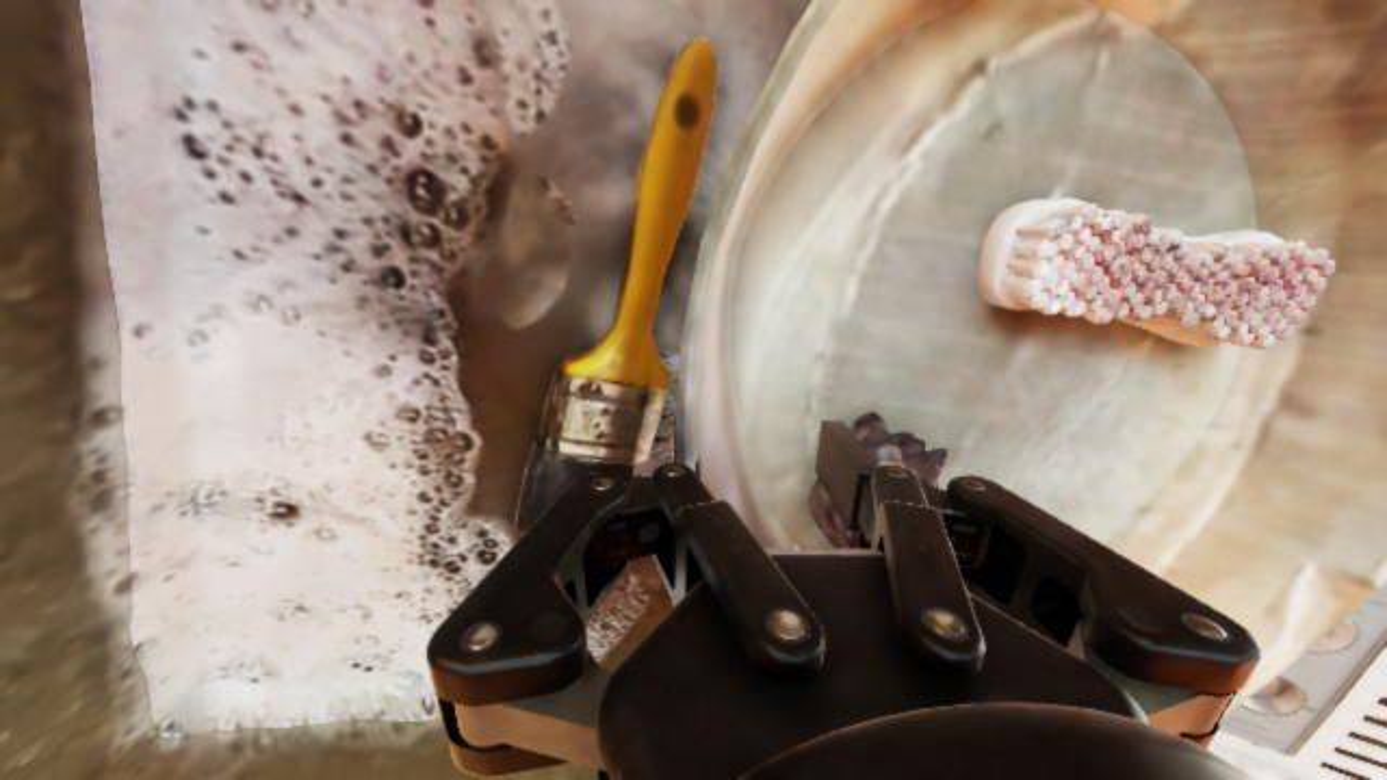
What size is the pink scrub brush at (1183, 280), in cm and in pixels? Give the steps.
Physical span ≈ 16.2 cm
Endpoints: (982, 245), (1312, 303)
Span in pixels = √((1312 − 982)² + (303 − 245)²) = 335 px
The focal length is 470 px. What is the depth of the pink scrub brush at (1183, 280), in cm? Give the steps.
Distance = focal length × physical span ÷ span in pixels = 470 × 16.2 ÷ 335 = 22.7 cm
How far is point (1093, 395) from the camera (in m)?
0.257
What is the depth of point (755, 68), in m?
0.184
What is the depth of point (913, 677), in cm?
7.3
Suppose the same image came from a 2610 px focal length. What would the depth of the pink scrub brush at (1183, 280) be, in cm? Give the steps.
Distance = focal length × physical span ÷ span in pixels = 2610 × 16.2 ÷ 335 = 126.2 cm
